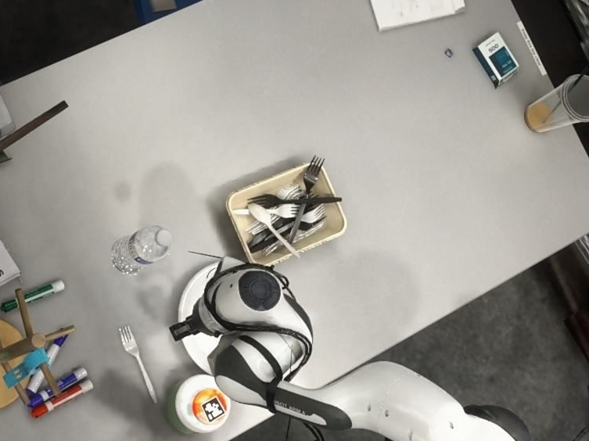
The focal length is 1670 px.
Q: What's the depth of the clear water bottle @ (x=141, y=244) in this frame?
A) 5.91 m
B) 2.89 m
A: B
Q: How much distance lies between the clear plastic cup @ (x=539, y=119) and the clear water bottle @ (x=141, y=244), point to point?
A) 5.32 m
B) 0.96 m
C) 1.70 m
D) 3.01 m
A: B
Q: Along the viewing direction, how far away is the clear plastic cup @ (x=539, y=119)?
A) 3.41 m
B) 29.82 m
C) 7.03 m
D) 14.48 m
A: A
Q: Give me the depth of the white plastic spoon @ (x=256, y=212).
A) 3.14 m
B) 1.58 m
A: A
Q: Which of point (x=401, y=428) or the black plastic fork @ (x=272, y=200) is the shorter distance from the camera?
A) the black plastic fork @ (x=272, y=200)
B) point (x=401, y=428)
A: B
